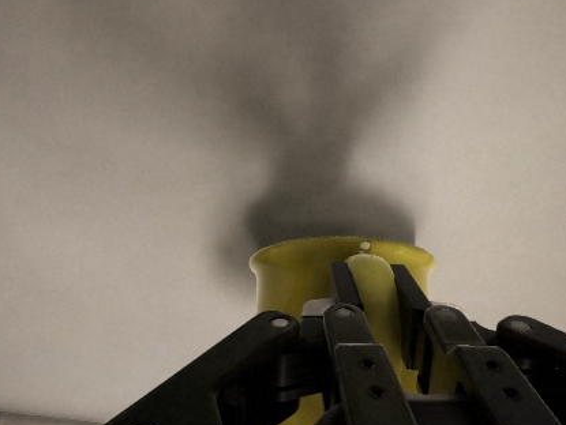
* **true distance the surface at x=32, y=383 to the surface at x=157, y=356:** 0.140 metres
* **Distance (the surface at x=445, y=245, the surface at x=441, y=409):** 0.170 metres
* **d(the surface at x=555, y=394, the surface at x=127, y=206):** 0.193 metres
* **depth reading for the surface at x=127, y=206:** 0.224 metres
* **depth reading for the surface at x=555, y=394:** 0.115 metres
